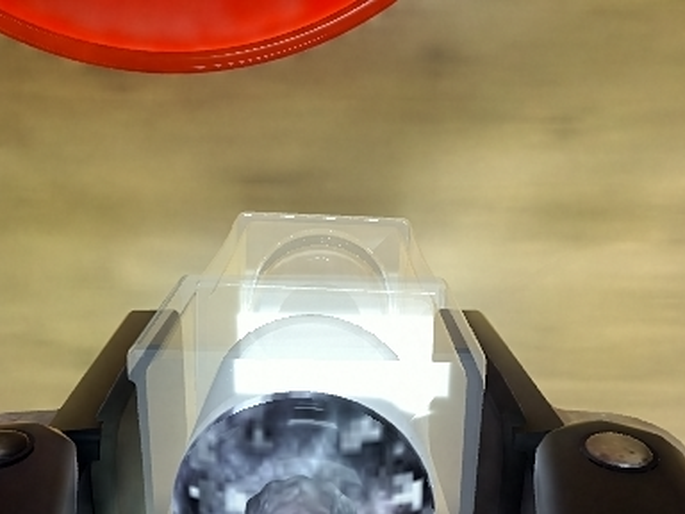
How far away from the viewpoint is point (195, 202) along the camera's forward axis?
160 mm

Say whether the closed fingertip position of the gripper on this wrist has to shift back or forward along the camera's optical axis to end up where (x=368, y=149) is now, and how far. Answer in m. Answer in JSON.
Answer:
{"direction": "forward", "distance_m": 0.052}

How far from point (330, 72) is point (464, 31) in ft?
0.094

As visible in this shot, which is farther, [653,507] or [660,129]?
[660,129]

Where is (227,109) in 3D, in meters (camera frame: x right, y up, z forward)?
(-0.024, 0.031, 0.155)

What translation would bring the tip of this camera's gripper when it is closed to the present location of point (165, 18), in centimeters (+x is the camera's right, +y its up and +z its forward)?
(-2.4, 5.6, 1.3)

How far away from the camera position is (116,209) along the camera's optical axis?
0.523 ft

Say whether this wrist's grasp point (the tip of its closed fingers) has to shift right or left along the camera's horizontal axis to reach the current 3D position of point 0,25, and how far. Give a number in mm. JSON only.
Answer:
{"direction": "left", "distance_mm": 41}

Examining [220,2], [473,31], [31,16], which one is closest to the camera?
[31,16]

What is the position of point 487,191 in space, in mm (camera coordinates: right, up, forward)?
(32, 14, 161)

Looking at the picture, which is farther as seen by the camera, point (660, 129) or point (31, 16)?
point (660, 129)

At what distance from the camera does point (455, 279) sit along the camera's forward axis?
0.544ft

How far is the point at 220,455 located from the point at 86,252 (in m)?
0.101

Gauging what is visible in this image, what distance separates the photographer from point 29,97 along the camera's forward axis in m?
0.153

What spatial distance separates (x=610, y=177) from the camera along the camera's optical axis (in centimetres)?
16.1

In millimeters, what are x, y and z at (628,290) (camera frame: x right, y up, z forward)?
(64, -7, 167)

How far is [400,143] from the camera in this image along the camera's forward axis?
0.517 feet

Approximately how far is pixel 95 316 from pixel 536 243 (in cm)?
10.1

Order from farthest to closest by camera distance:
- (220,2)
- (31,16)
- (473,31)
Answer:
(473,31) > (220,2) > (31,16)

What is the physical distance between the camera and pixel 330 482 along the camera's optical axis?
0.074m

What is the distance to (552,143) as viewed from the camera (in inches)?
6.24

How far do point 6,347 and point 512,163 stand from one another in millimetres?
122

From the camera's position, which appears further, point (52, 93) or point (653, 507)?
point (52, 93)

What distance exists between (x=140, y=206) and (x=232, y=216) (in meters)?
0.021

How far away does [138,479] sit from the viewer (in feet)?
0.246

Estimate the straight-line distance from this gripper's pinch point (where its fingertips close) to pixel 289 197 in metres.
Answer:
0.062
